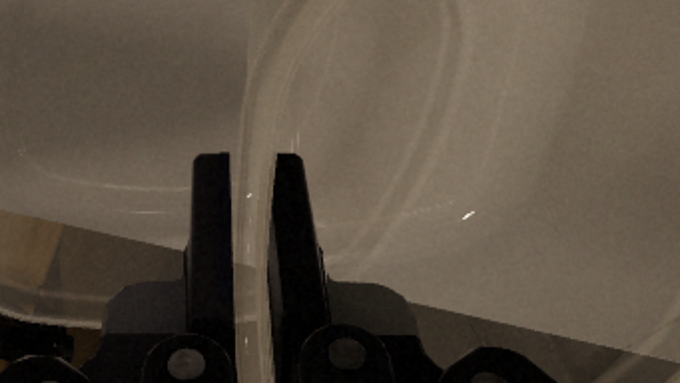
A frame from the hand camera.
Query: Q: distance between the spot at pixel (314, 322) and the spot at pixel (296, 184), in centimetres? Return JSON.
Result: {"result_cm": 2.7}
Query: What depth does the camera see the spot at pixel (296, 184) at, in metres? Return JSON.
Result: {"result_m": 0.133}
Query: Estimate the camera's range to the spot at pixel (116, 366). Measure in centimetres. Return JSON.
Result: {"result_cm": 10.7}
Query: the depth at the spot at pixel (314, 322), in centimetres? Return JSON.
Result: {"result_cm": 11.3}
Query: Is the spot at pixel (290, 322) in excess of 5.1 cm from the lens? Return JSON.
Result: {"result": true}
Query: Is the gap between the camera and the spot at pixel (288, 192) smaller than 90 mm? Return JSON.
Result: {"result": false}
